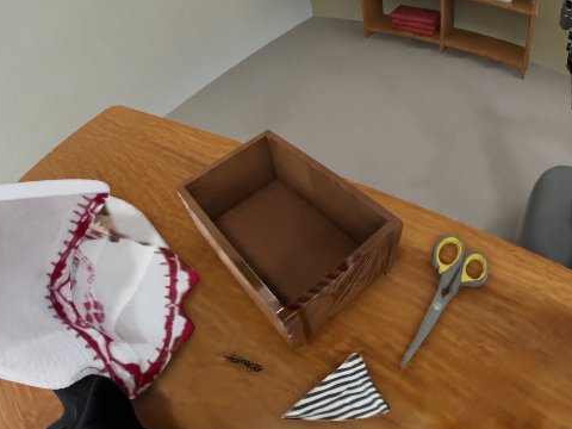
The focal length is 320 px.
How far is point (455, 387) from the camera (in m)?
0.206
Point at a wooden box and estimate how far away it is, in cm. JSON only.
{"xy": [324, 237], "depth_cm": 34.9}
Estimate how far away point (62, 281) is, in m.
0.278
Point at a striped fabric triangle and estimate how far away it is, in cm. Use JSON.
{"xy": [329, 397], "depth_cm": 23.5}
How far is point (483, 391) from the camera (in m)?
0.194
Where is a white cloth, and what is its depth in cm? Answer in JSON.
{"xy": [111, 279], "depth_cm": 37.8}
